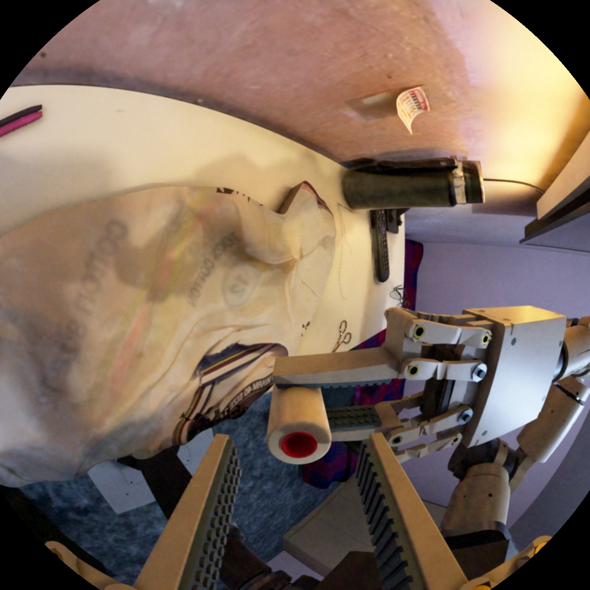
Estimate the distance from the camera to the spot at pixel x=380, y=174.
358 mm
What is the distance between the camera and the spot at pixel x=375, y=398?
1656 mm
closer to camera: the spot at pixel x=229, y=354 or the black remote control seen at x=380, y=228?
the spot at pixel x=229, y=354
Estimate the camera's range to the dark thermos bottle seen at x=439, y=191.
303 mm
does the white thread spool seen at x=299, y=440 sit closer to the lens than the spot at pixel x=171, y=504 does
yes
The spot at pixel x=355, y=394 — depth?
1456 mm
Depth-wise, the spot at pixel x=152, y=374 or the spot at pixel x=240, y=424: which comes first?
the spot at pixel x=152, y=374
